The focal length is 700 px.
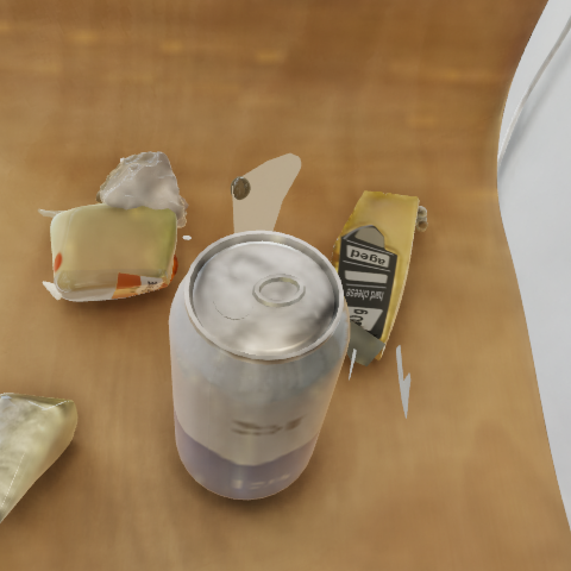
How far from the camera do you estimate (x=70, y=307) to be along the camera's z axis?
36.5 cm

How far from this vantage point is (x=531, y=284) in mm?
858

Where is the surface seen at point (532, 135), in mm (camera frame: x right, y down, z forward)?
(277, -169, 784)

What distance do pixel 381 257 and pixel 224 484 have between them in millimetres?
146

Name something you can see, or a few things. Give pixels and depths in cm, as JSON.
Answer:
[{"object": "opened food packet", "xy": [130, 262], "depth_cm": 33.0}]

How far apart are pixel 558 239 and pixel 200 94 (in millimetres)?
515

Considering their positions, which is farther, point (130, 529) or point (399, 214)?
point (399, 214)

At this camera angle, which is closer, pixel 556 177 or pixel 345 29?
pixel 345 29

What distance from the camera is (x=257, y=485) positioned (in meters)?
0.30

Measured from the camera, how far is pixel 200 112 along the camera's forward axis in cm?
43.3

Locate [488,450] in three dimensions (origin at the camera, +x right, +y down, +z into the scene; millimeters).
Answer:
(101, 82, 344)

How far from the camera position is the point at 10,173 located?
0.41 meters

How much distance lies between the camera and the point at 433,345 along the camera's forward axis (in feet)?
1.23

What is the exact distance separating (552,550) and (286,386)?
171 mm

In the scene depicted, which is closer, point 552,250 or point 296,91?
point 296,91

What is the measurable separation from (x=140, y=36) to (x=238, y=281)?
0.762 feet

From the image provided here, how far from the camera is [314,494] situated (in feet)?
1.06

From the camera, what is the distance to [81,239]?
12.76 inches
